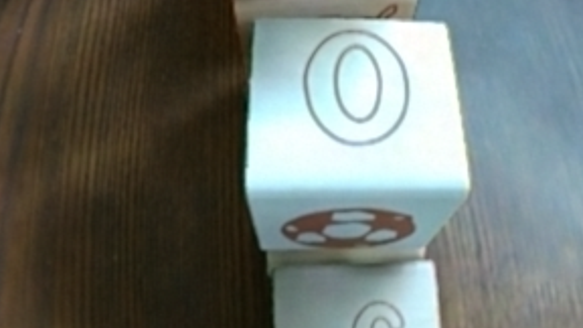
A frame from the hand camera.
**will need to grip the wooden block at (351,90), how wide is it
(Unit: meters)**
0.030 m

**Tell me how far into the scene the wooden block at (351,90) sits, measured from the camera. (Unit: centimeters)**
7.1 cm

